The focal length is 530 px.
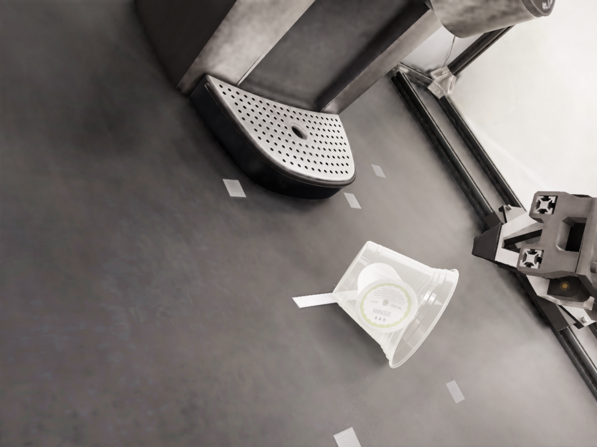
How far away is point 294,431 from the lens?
1.110 feet

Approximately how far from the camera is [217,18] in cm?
42.4

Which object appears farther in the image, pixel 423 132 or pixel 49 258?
pixel 423 132

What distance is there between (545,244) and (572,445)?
1.406 feet

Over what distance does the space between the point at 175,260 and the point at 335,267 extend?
0.554 feet

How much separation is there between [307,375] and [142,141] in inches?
8.33

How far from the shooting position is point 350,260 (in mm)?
500

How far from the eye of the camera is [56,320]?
0.28m

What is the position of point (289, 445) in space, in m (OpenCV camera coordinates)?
(-0.006, 0.138, 0.329)

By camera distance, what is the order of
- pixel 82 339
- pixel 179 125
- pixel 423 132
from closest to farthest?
pixel 82 339
pixel 179 125
pixel 423 132

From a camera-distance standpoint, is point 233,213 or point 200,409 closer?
point 200,409

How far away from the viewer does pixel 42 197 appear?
31.4 centimetres

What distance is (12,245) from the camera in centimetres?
28.4

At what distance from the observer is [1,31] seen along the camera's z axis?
14.56 inches

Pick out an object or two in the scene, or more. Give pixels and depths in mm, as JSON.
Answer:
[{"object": "perforated tray", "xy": [230, 105], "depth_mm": 452}, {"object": "clear cup", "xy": [399, 324], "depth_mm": 400}]

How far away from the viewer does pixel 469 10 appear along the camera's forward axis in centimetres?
37.5

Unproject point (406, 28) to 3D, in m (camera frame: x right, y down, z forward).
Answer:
(0.102, -0.184, 0.501)

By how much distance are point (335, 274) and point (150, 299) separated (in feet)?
0.63
